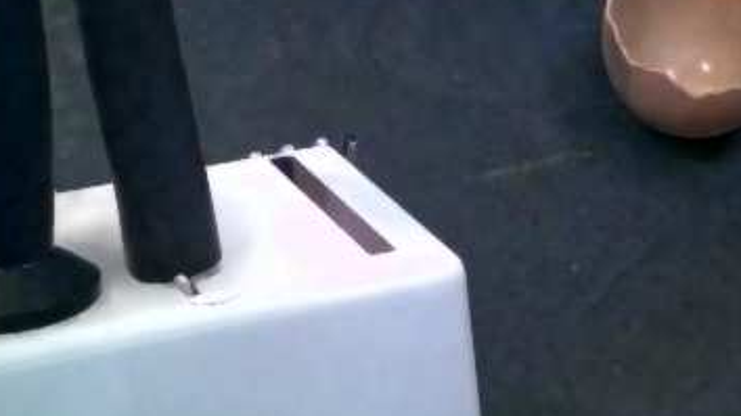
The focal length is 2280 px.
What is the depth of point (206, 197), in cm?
30.6
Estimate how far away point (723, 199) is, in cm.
50.7
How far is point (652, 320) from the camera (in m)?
0.479
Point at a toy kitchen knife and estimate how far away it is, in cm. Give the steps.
Position in the image: (141, 63)
Endpoints: (90, 84), (186, 65)
Apparent span = √((186 - 90)² + (84 - 65)²) = 98 px
Physical span ≈ 1.3 cm
Depth = focal length × physical span / apparent span = 2280 × 1.3 / 98 = 30.2 cm
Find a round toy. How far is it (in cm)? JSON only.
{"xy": [727, 47], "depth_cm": 52.8}
